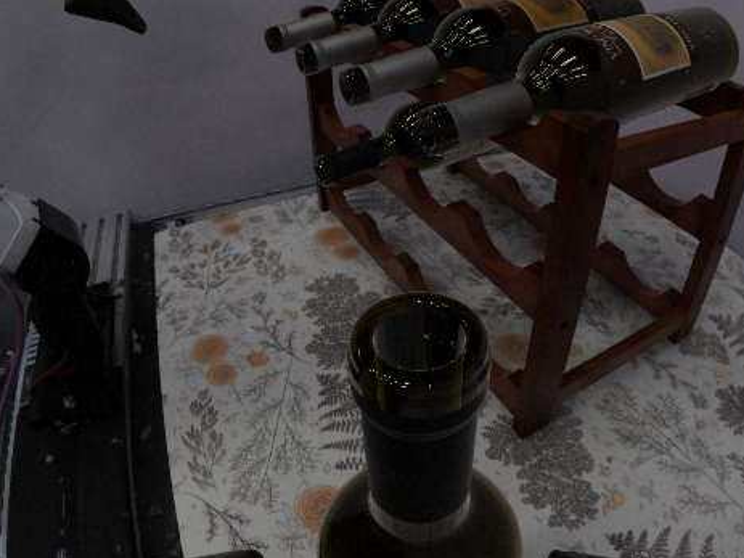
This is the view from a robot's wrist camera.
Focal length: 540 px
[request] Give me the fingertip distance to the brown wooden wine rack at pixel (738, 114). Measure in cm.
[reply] 39.4 cm
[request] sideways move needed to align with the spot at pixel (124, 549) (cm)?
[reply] left 21.7 cm
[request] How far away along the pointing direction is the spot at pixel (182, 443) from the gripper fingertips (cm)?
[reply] 27.5 cm
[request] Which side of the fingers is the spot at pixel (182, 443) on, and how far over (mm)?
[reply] left 195 mm
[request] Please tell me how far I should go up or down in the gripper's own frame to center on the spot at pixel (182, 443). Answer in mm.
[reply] down 190 mm
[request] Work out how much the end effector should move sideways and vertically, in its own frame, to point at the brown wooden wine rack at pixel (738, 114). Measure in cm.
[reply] right 25.2 cm and up 8.8 cm
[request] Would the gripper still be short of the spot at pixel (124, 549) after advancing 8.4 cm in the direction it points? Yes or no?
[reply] yes
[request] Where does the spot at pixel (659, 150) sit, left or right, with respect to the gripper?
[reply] right
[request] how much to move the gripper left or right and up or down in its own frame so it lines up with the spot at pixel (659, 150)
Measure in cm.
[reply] right 15.8 cm and up 5.9 cm
